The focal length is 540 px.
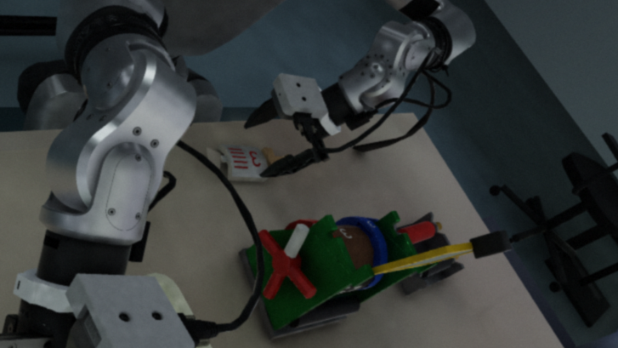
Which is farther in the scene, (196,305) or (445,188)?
(445,188)

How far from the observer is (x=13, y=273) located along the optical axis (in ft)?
1.511

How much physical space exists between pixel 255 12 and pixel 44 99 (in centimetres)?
31.4

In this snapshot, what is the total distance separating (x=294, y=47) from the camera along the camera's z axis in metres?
2.615

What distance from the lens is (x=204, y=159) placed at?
39.0cm

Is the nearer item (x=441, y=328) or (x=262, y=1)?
(x=262, y=1)

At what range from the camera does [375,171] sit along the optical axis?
36.25 inches

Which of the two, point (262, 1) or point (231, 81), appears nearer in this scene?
point (262, 1)

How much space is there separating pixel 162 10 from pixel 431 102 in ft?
1.415

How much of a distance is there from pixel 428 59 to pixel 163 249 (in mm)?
360

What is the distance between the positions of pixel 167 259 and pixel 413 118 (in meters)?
0.698

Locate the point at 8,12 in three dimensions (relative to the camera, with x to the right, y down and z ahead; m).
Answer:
(-0.929, -0.498, 1.632)

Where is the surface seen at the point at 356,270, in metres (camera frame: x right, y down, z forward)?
(0.044, 0.090, 0.506)

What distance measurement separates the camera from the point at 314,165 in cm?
82.3

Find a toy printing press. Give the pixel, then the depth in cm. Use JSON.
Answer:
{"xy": [291, 265], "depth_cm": 54.1}

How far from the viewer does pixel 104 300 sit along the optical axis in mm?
266

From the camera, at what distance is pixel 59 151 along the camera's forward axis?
301mm

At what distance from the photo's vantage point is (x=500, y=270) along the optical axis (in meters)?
1.001
